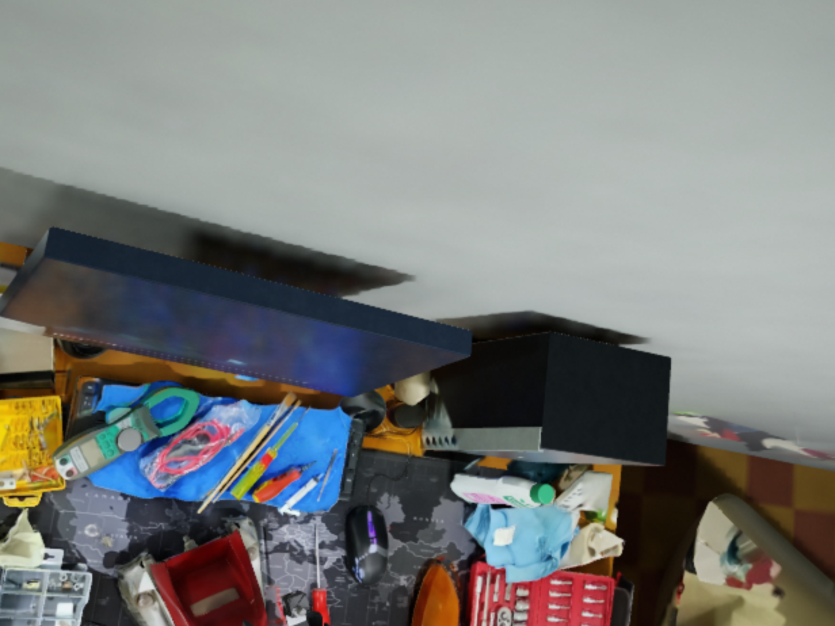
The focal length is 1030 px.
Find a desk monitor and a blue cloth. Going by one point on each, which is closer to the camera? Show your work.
Desk monitor: at (290, 336), depth ≈ 126.3 cm
Blue cloth: at (316, 423), depth ≈ 157.7 cm
Comparison: 126.3 < 157.7
Closer to the camera: desk monitor
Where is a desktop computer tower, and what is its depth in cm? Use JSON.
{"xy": [549, 374], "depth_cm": 144.9}
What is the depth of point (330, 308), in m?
1.20
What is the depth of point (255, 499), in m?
1.51
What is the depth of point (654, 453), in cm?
152.9
